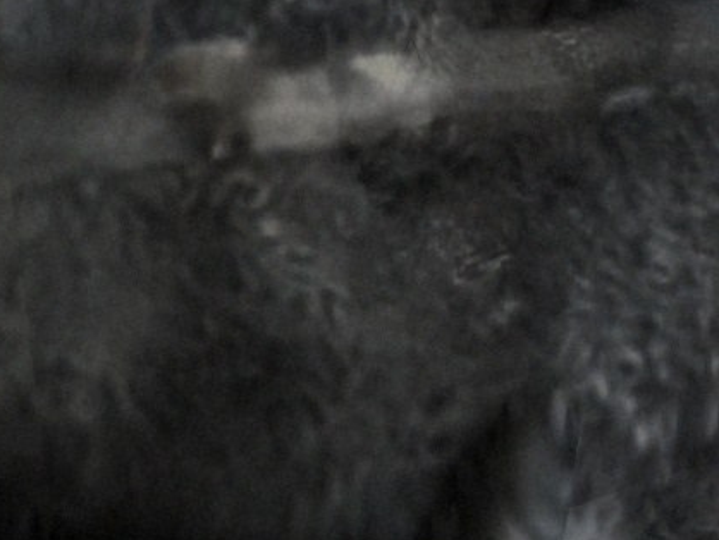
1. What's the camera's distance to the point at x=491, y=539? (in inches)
Somewhere near 4.6 inches.
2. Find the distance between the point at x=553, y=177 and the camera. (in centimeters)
It's about 13.2 centimeters away.
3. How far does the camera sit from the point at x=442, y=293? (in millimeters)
Approximately 126 millimeters.
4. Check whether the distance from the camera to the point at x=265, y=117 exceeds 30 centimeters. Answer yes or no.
No
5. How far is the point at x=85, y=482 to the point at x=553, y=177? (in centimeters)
Somewhere around 5.7 centimeters.
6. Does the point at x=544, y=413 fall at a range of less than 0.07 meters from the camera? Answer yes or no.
No
